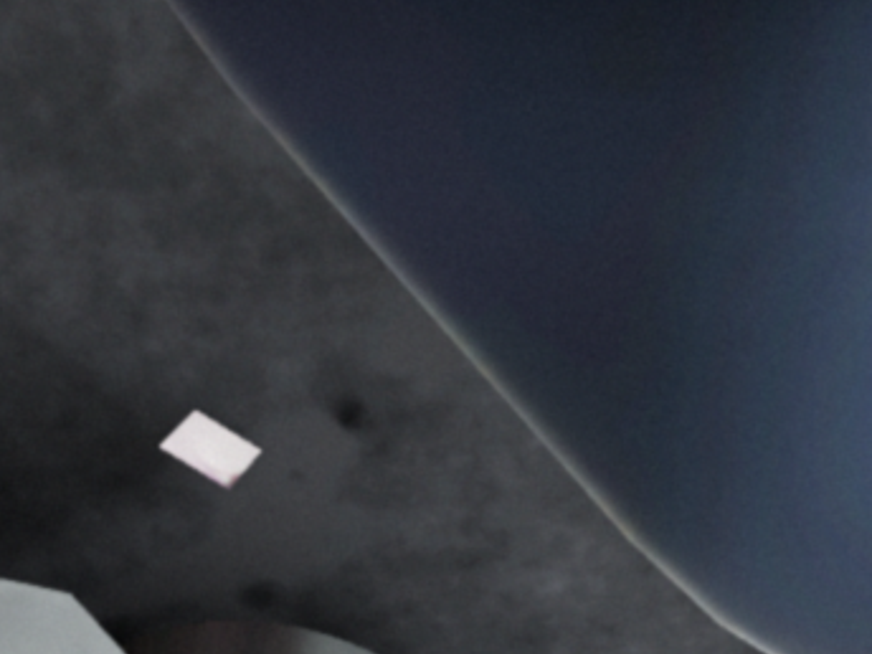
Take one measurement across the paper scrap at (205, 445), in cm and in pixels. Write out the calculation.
Actual size ≈ 4.5 cm
Endpoints: (177, 428), (245, 470)
Size in the image = sqrt((245 - 177)^2 + (470 - 428)^2) = 80 px
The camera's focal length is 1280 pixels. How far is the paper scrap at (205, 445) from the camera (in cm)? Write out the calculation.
Depth = focal length * actual size / size in the image = 1280 * 4.5 / 80 = 72.0 cm
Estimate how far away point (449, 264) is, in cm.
20.0
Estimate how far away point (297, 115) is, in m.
0.186
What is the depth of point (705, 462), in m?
0.220
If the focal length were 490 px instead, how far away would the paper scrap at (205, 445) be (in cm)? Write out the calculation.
Depth = focal length * actual size / size in the image = 490 * 4.5 / 80 = 27.6 cm
